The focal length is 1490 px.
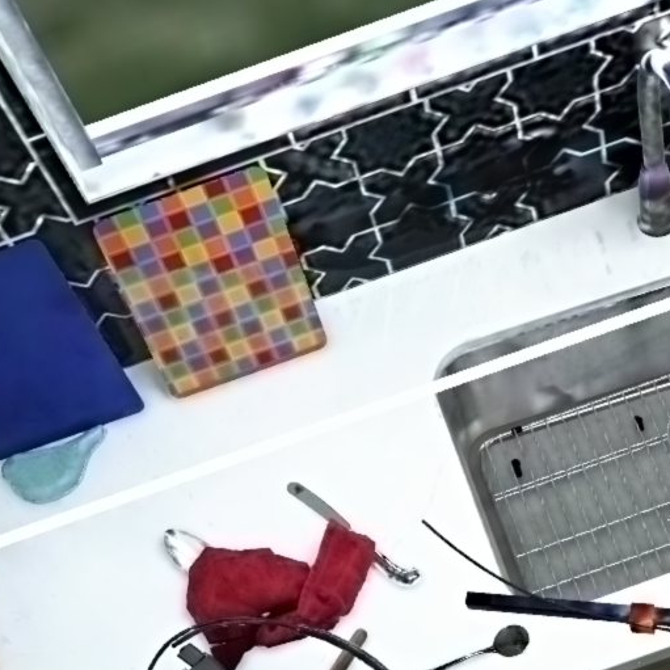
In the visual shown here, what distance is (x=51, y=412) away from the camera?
2045mm

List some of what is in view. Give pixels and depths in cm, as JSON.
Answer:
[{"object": "colourful checkered slab", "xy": [249, 311], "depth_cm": 200.0}, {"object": "red cloth", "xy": [310, 605], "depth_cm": 181.5}]

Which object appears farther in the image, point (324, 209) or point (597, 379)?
point (597, 379)

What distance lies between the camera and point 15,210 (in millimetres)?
1825

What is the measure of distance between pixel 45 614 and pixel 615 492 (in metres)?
0.812

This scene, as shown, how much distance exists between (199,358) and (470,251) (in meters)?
0.406

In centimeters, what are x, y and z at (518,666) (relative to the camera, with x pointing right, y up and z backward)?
(21.9, -39.5, -175.2)

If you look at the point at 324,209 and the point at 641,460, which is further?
the point at 641,460

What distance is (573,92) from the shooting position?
191.2cm

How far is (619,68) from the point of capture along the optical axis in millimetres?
1899

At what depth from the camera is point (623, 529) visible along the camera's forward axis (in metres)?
2.086

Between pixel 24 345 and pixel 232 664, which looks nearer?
pixel 232 664

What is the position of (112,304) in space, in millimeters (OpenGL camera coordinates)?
(-296, 39, -2008)

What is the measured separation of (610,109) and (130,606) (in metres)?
0.895

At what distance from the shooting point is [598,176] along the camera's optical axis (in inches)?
81.00

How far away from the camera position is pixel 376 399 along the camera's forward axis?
78.78 inches

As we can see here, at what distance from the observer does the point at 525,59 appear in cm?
184.4

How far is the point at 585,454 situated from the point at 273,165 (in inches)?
25.65
